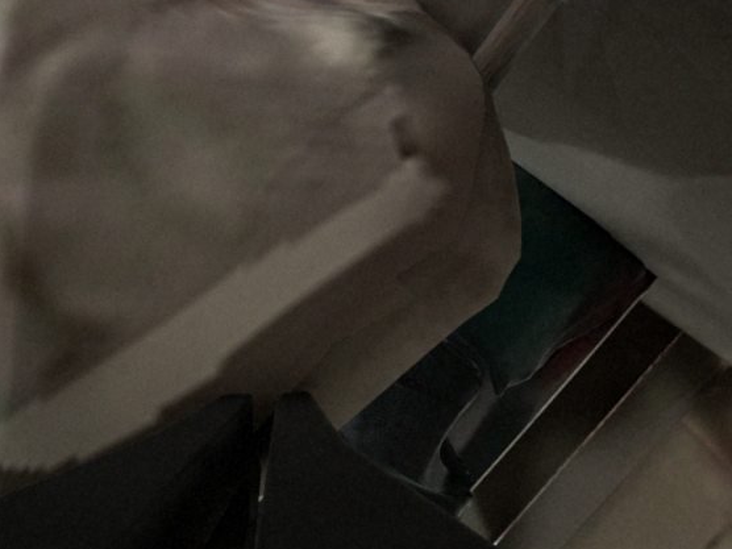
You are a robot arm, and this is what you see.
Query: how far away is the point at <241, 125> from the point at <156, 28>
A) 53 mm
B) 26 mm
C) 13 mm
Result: B)
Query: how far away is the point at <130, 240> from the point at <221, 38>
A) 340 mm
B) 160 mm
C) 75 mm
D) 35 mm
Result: D)
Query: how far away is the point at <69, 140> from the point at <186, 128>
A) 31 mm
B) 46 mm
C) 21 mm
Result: C)
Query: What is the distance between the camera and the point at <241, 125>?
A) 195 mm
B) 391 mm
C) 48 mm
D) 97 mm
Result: D)
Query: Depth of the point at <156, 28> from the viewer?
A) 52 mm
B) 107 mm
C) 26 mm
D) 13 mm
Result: B)
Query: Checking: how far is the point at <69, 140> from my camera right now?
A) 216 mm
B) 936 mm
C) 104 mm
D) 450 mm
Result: C)
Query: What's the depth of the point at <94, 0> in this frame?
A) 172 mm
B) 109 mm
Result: B)
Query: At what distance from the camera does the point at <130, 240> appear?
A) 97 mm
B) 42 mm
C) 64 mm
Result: A)
